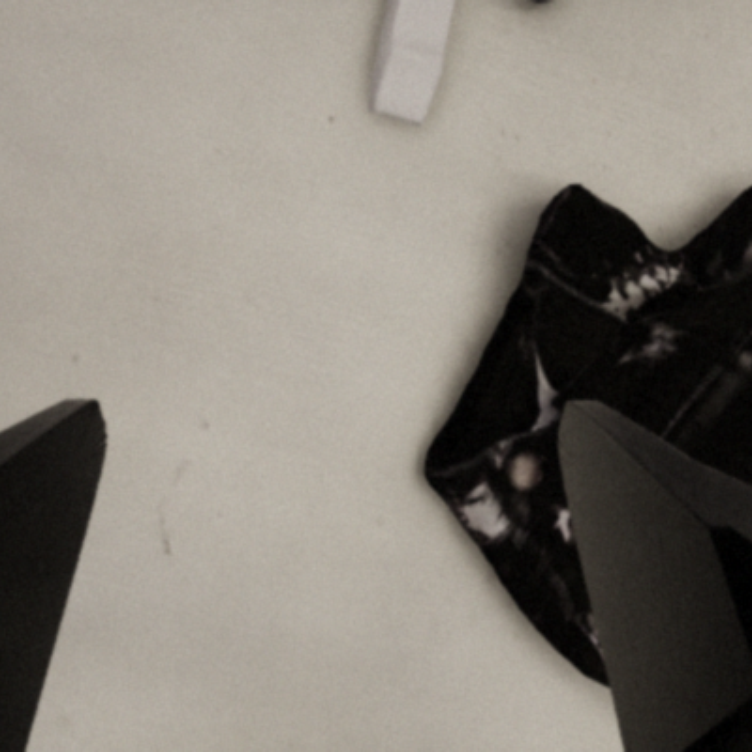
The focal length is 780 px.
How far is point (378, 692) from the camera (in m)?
0.369
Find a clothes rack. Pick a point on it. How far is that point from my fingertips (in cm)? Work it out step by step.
Where the fingertips would meet: at (323, 399), depth: about 14.3 cm
Clothes rack: at (397, 59), depth: about 35.9 cm
Forward = object depth - fingertip depth = 35.9 - 14.3 = 21.6 cm
Right of the fingertips: about 2.0 cm
Down from the fingertips: about -15.0 cm
Distance = sqrt(forward^2 + right^2 + down^2) = sqrt(21.6^2 + 2.0^2 + (-15.0)^2) = 26.4 cm
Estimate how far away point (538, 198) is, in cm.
39.9
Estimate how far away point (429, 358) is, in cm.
38.1
